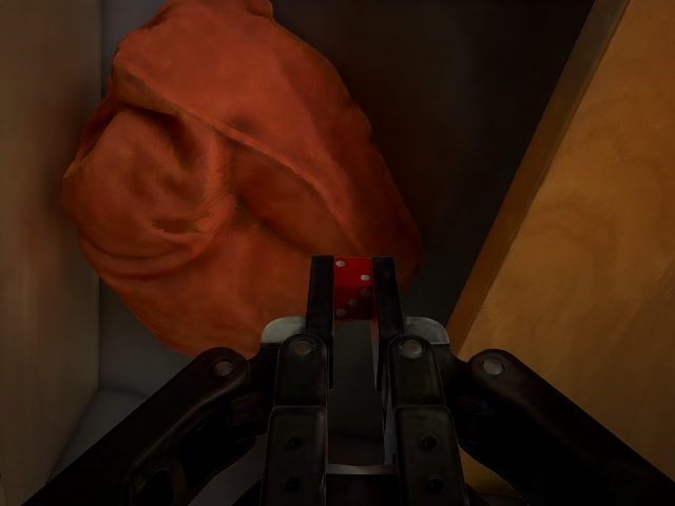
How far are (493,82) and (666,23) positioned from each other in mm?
244

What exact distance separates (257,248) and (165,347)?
0.273 metres

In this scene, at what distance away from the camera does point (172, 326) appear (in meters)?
0.388

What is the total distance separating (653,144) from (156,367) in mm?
524

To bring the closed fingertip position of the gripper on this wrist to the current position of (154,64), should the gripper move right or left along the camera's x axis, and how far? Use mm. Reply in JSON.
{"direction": "left", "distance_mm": 96}

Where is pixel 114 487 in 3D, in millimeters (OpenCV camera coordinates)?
(-42, 44, 105)

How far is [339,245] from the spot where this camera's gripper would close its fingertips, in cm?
16.6

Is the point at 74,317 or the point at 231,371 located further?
the point at 74,317

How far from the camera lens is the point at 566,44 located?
0.400 m

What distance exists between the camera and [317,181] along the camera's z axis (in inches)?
12.32

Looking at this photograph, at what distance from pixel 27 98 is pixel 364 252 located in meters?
0.219

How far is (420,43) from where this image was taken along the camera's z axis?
1.328 ft

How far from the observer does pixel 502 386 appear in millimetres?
126

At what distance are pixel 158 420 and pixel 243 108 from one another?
19.6cm

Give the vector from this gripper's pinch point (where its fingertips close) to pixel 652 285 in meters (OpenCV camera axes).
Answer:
(0.128, 0.004, 0.056)

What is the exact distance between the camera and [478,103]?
42.6 cm

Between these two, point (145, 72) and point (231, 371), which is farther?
point (145, 72)

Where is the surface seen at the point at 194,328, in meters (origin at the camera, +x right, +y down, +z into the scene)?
(-0.098, 0.052, 0.386)

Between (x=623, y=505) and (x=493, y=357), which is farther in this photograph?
(x=493, y=357)

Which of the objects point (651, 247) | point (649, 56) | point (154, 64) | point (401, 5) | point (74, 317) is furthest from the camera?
point (74, 317)

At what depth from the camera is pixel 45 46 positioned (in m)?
0.336

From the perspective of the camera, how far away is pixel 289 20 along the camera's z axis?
40.0cm

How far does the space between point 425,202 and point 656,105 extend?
0.283 meters

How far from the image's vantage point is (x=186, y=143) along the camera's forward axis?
0.283 meters

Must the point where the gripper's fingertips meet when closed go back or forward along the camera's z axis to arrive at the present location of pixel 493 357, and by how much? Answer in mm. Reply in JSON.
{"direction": "back", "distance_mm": 47}

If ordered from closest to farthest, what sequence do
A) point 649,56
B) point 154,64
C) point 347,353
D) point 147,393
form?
point 649,56 → point 154,64 → point 347,353 → point 147,393

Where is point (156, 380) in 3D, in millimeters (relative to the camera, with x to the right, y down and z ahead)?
(-196, 137, 606)
